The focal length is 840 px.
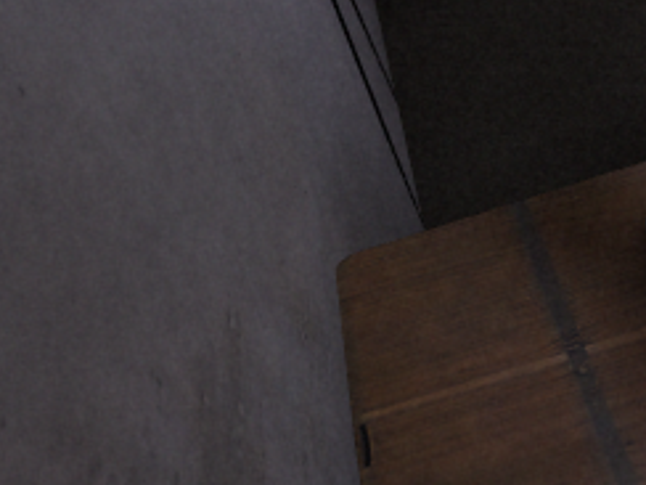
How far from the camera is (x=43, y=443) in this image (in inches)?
14.12

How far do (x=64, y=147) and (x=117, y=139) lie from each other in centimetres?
6.7

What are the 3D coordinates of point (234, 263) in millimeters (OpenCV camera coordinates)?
(-64, 16, 647)

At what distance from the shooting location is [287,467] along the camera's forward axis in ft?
2.031

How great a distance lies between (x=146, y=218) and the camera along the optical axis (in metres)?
0.522

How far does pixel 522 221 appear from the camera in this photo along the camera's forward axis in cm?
92.4

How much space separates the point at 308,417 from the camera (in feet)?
2.312

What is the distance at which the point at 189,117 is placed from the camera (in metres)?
0.653

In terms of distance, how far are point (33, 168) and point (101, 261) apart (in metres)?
0.060

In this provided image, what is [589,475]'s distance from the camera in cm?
71.2

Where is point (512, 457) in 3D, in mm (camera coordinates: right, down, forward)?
(171, 195, 750)

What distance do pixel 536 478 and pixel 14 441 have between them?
1.668 feet

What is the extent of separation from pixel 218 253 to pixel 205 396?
0.428ft

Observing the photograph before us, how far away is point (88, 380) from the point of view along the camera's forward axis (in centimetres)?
40.5

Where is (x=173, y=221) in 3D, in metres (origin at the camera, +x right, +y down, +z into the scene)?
(-0.093, -0.014, 0.560)

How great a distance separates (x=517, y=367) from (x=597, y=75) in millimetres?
1735

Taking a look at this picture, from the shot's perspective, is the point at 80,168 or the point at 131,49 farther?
the point at 131,49

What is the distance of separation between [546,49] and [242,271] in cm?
205.1

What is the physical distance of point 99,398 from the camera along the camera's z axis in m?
0.409
